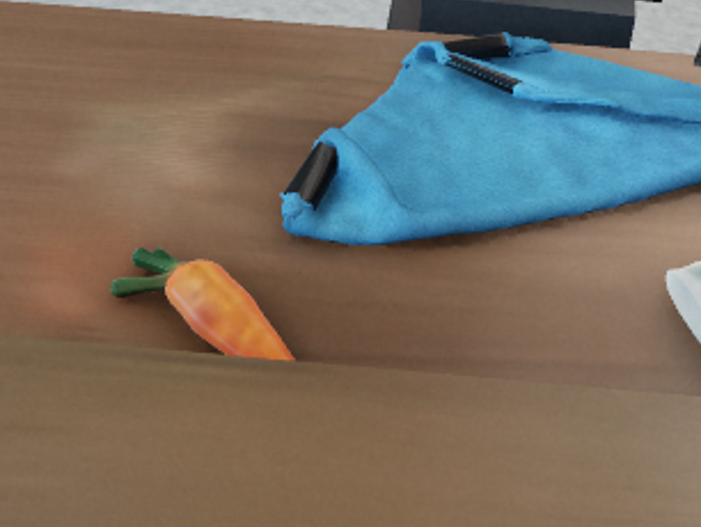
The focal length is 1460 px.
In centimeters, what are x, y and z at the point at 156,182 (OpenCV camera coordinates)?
(-10.4, -4.4, 79.3)

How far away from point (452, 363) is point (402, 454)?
0.207m

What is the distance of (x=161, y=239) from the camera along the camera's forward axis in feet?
2.485

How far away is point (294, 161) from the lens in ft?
2.665

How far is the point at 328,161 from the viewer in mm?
783

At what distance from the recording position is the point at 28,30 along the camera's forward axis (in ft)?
2.957

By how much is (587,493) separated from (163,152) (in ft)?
1.316

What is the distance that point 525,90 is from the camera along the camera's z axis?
2.759 ft

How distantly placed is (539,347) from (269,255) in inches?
5.80

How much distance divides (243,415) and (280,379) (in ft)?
0.072

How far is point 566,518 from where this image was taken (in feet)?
1.560

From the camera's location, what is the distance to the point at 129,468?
1.582 ft

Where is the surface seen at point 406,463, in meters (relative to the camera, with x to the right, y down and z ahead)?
(0.019, 0.067, 0.490)

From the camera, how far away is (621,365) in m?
0.700
